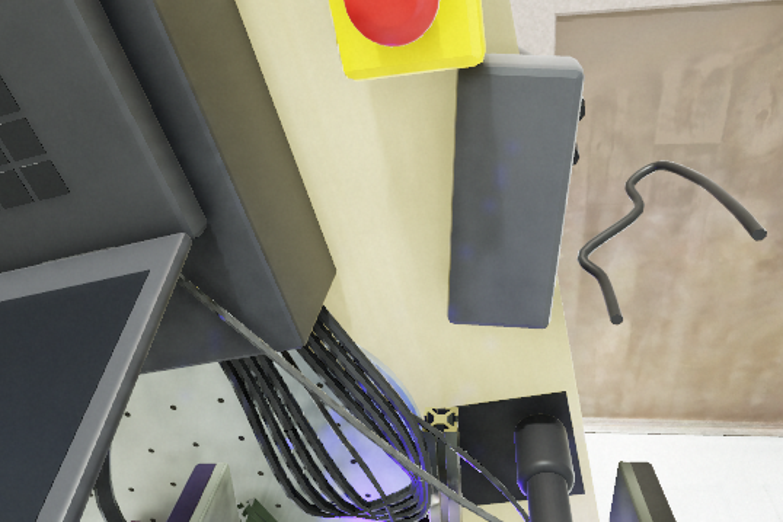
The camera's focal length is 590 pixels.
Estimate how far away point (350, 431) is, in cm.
45.8
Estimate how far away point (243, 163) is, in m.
0.290
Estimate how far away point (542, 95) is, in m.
0.297
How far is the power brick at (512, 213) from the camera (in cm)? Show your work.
Real size ≈ 15.9 cm
Edge pixels: (506, 327), (521, 55)
Size in pixels = √((521 − 506)² + (327 − 55)²) = 272 px
Distance = focal length × real size / size in pixels = 590 × 15.9 / 272 = 34.5 cm
